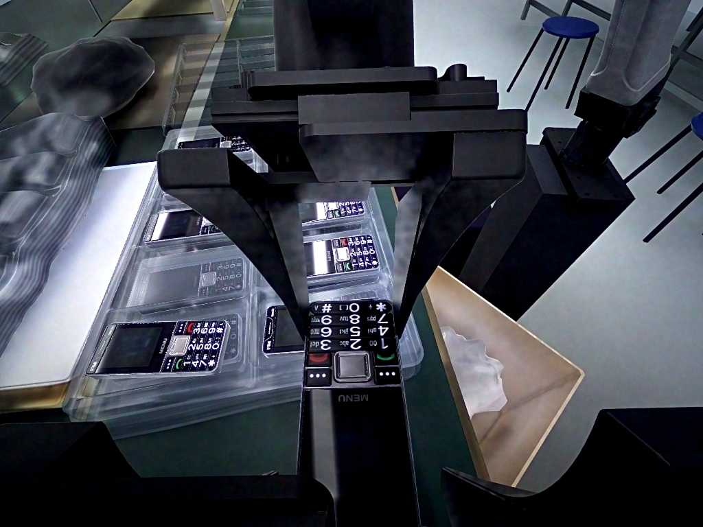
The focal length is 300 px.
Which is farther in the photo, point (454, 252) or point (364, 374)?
point (454, 252)

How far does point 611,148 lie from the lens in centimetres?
45.8

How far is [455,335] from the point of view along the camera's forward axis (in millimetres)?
736

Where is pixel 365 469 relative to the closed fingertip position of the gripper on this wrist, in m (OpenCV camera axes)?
(0.002, -0.011, -0.010)

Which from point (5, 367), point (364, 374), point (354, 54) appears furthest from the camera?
point (5, 367)

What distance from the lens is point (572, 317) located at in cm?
118.0

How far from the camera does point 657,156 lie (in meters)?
1.334

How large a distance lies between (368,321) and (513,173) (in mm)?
113

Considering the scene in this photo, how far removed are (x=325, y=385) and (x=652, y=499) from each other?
125 millimetres

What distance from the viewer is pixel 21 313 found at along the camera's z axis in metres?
0.345

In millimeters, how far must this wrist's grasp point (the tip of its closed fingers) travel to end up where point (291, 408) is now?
180

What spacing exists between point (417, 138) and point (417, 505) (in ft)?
0.453

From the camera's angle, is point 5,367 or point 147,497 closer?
point 147,497

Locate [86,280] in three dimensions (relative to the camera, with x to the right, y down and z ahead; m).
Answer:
(-0.327, 0.022, 0.373)

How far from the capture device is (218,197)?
8.7 cm

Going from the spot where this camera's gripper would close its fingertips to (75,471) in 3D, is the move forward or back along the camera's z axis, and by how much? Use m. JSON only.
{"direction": "back", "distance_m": 0.093}

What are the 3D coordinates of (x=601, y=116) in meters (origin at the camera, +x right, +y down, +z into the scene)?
(0.347, -0.205, 0.420)

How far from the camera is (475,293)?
0.735m

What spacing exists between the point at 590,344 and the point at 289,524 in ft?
4.668

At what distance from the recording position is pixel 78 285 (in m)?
0.370

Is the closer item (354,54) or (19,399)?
(354,54)

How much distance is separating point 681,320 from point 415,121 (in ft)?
5.524

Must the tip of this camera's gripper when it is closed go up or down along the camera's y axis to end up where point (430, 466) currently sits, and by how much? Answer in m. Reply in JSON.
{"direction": "down", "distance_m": 0.084}

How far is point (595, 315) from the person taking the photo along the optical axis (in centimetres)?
118.2

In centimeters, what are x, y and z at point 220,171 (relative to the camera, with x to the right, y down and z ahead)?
(-3.4, -2.4, 7.9)

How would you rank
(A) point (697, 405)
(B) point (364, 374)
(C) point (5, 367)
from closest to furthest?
(B) point (364, 374) < (C) point (5, 367) < (A) point (697, 405)

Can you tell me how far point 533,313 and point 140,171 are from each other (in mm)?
1319
